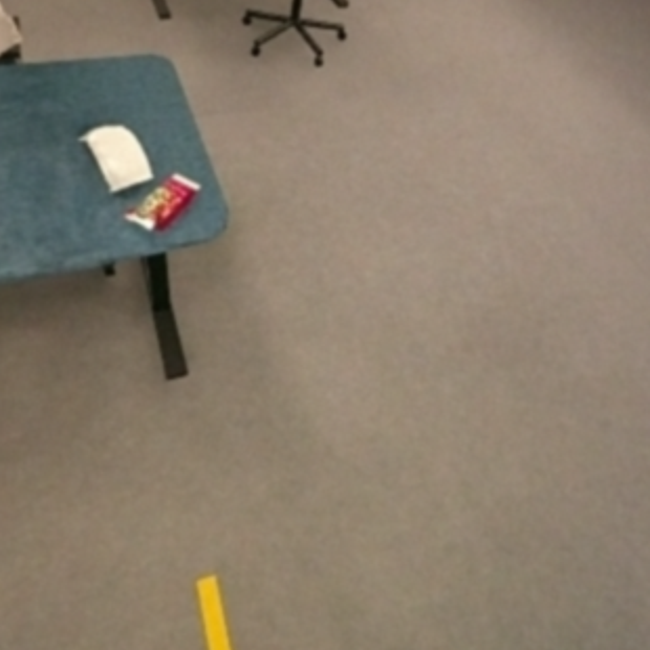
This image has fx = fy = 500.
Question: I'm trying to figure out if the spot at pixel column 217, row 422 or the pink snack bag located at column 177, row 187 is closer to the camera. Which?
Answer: It's the pink snack bag located at column 177, row 187.

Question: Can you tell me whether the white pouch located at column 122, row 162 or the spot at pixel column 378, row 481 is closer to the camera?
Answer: The white pouch located at column 122, row 162, I think.

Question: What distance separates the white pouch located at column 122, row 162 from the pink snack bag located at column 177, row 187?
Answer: Somewhere around 0.14 m.

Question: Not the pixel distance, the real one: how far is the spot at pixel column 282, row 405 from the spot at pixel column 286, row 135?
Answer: Close to 1.37 m.

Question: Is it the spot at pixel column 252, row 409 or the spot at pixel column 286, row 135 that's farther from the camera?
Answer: Looks like the spot at pixel column 286, row 135.

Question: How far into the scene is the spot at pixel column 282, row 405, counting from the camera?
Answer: Roughly 1.60 m from the viewpoint.

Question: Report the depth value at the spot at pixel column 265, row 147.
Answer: Its depth is about 2.24 m.

